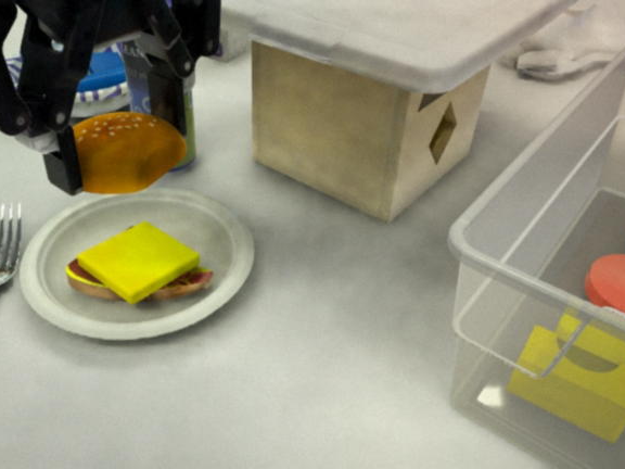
Looking at this photo, would you say the toy bun located at (115, 144) is nearer to the camera than the toy cheese located at (156, 255)?
=> Yes
From where this photo was taken, how far away is point (254, 81)?
=> 47.7cm
I need the actual distance from the toy cheese located at (156, 255) to the toy bun located at (115, 144), not the on-screen one.
=> 10.4cm
How far back from the lens is point (510, 122)?
=> 60.4cm
Distance of point (307, 52) from camera < 88cm?
=> Yes
